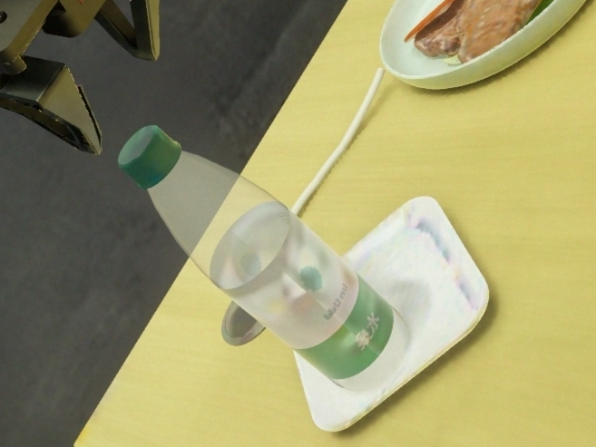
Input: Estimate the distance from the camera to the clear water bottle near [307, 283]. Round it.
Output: It's 52cm away.
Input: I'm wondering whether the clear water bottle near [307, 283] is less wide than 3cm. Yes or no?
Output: No
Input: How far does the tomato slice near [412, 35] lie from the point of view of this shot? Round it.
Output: That's 76cm.
